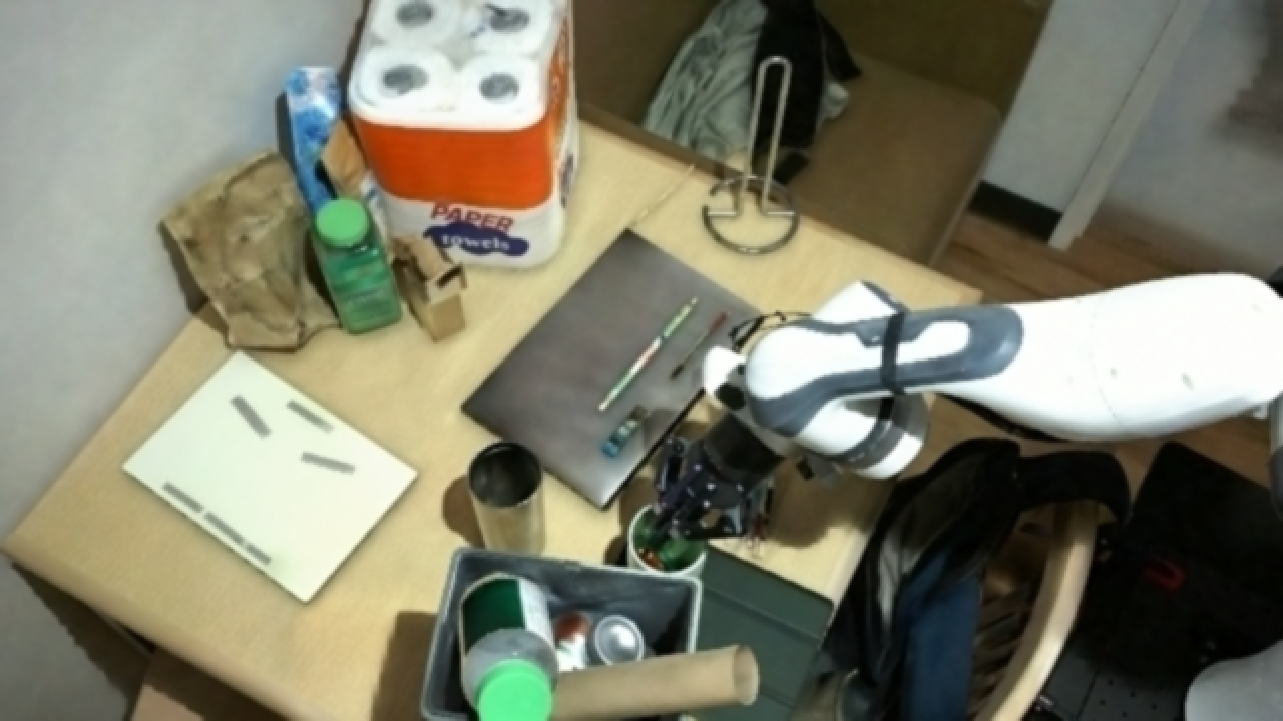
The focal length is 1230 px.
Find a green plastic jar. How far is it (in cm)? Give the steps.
Position in the image: (369, 293)
Edges: (325, 275), (386, 255)
Span in the image = √((386 − 325)² + (275 − 255)²) = 64 px
Actual span ≈ 7.7 cm
Distance = focal length × actual span / span in the image = 1230 × 7.7 / 64 = 148.0 cm
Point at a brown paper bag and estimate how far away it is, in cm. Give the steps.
Position in the image: (259, 285)
Edges: (215, 174), (307, 342)
Span in the image = √((307 − 215)² + (342 − 174)²) = 192 px
Actual span ≈ 23.7 cm
Distance = focal length × actual span / span in the image = 1230 × 23.7 / 192 = 151.8 cm
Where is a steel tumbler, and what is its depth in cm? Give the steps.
Position in the image: (520, 487)
Edges: (473, 500), (543, 496)
Span in the image = √((543 − 473)² + (500 − 496)²) = 70 px
Actual span ≈ 7.4 cm
Distance = focal length × actual span / span in the image = 1230 × 7.4 / 70 = 130.0 cm
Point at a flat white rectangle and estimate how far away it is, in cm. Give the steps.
Position in the image: (331, 495)
Edges: (219, 540), (320, 404)
Span in the image = √((320 − 219)² + (540 − 404)²) = 169 px
Actual span ≈ 20.4 cm
Distance = focal length × actual span / span in the image = 1230 × 20.4 / 169 = 148.5 cm
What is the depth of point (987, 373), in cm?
90.9
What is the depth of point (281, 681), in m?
1.38
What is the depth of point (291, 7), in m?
1.52
